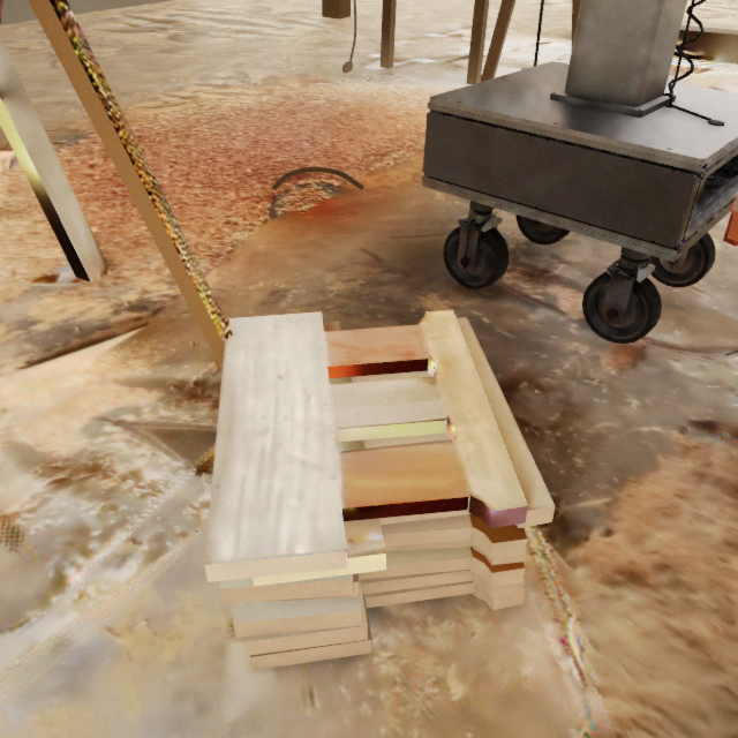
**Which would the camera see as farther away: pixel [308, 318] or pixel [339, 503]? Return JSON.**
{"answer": "pixel [308, 318]"}

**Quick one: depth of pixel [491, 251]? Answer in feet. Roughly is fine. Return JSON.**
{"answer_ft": 5}

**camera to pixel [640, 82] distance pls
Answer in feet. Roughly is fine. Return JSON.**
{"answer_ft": 4}

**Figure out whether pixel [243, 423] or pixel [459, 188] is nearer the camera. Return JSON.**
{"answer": "pixel [243, 423]"}

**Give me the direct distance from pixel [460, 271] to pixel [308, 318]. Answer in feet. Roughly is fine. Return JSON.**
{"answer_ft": 2}

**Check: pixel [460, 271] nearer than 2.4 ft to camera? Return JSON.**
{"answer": false}

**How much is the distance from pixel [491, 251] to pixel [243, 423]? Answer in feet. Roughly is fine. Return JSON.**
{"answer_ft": 3}

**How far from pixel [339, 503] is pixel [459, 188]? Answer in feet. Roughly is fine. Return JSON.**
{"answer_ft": 3}

